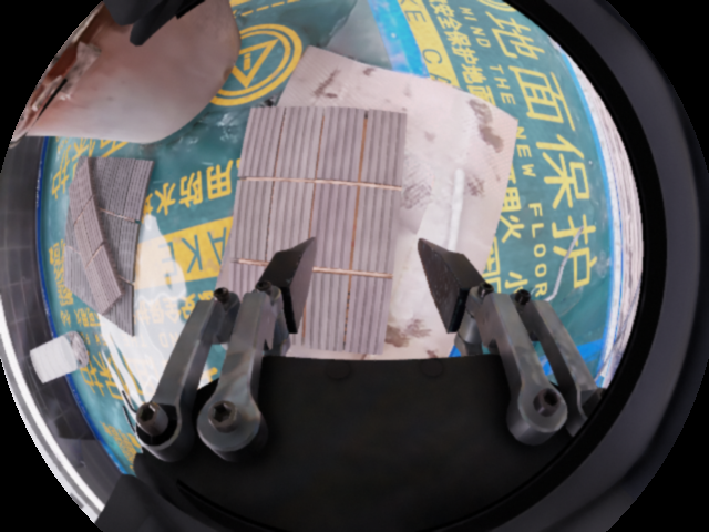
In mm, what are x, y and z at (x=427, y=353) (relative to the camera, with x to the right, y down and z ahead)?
(94, 113, 306)

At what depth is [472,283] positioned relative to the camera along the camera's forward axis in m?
0.080

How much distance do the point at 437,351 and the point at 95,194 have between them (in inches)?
24.94

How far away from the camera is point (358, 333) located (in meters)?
0.289

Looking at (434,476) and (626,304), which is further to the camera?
(626,304)

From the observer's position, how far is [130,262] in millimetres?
291

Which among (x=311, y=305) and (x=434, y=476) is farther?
(x=311, y=305)

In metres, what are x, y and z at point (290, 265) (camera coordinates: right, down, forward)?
(-0.023, 0.000, 0.090)

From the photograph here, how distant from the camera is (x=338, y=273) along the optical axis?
0.288m

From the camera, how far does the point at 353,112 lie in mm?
260

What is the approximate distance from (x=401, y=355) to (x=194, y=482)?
0.306m

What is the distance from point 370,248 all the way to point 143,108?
318mm

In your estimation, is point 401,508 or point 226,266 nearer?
point 401,508

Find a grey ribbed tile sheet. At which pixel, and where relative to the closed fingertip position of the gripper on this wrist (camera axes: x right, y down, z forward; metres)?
[114,178], offset (-0.420, -0.136, 0.139)

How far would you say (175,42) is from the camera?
131 millimetres

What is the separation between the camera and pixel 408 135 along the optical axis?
0.906 ft

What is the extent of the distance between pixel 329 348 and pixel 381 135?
0.848 ft

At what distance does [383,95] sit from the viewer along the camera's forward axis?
0.885 ft
